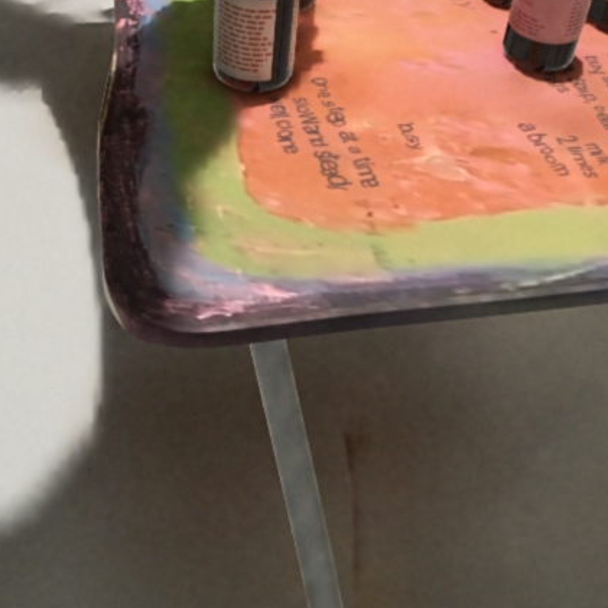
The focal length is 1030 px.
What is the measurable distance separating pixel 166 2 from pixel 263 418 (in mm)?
294

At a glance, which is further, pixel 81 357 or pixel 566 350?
pixel 566 350

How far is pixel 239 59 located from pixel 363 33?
0.332 ft

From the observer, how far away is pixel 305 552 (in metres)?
0.538

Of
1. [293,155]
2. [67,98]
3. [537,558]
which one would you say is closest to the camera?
[293,155]

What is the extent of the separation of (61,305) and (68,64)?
33.4cm

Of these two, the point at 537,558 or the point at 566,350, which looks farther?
the point at 566,350

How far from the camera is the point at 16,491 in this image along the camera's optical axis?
665mm

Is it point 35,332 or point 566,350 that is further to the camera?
point 566,350

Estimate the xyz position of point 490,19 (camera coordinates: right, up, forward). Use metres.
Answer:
(0.114, 0.174, 0.624)

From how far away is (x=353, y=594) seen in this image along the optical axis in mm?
643

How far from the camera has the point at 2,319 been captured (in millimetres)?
765

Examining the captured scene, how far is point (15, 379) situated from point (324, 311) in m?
0.364

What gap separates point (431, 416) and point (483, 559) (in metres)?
0.115

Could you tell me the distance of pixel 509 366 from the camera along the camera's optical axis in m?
0.791

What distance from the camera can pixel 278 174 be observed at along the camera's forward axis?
501mm

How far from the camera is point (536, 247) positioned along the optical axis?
47.9 cm

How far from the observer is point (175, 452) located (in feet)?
2.298

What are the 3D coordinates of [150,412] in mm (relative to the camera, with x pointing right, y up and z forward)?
(-107, -76, 722)

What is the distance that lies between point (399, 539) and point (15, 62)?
617 millimetres

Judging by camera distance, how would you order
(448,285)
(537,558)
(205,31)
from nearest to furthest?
(448,285) < (205,31) < (537,558)

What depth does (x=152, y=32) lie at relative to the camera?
58.2 cm

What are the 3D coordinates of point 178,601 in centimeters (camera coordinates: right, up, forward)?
(-7.6, -17.9, 62.6)
